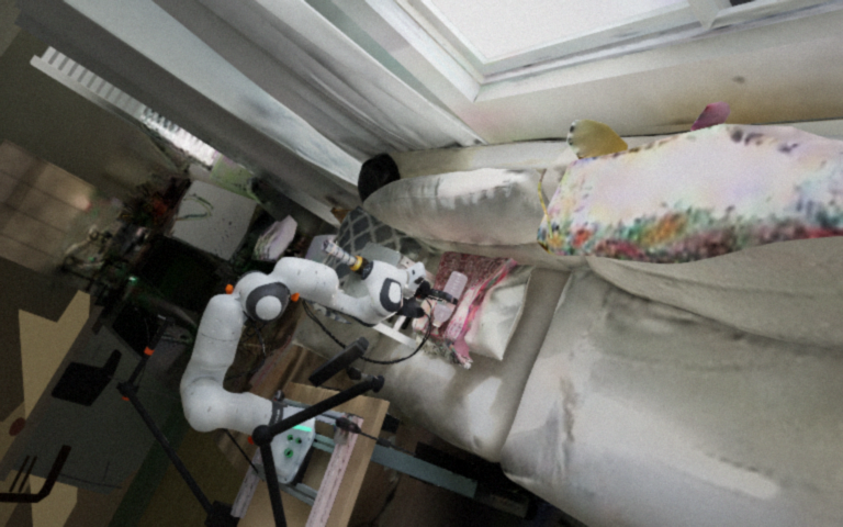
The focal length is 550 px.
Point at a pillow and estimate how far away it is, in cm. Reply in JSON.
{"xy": [508, 301], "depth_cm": 172.4}
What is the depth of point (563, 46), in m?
1.46
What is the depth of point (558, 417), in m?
1.53
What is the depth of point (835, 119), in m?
1.04
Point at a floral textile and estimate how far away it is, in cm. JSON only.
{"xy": [660, 222], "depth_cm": 110.0}
